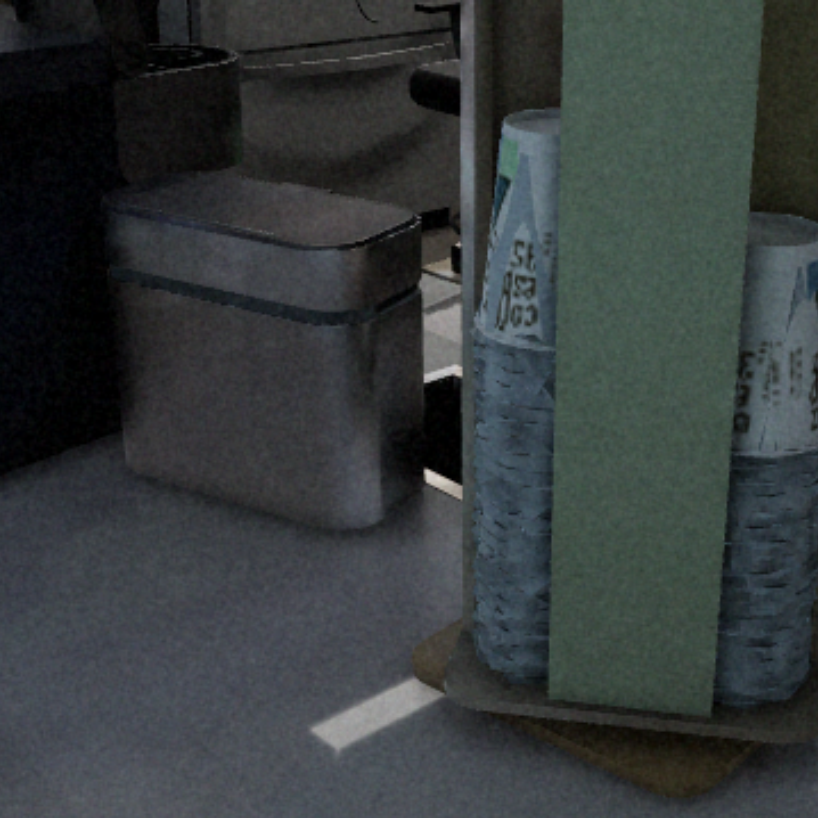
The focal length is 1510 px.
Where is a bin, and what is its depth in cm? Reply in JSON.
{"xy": [308, 374], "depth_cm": 107.4}
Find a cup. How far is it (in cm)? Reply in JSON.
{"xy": [520, 299], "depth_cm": 79.1}
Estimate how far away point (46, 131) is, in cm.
113.8
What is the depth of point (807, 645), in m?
0.866
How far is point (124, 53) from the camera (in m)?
1.174
